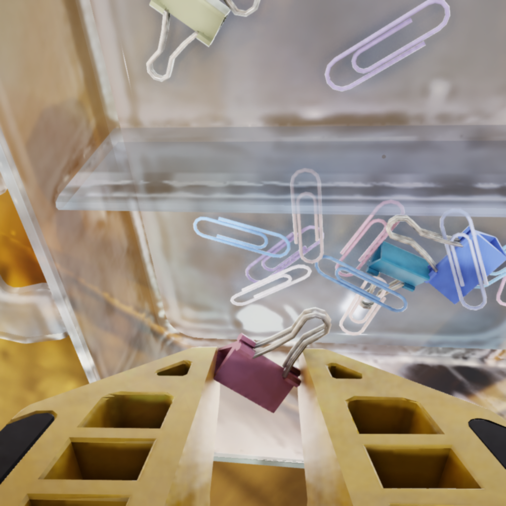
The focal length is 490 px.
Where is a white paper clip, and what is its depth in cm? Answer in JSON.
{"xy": [267, 279], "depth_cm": 14.6}
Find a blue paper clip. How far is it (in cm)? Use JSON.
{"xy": [288, 242], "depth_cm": 13.8}
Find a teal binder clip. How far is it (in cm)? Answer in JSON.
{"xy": [387, 260], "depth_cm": 13.3}
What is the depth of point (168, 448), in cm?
6.2
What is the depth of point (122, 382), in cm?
7.9
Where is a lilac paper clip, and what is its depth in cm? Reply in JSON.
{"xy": [465, 235], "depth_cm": 12.6}
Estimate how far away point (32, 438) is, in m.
0.064
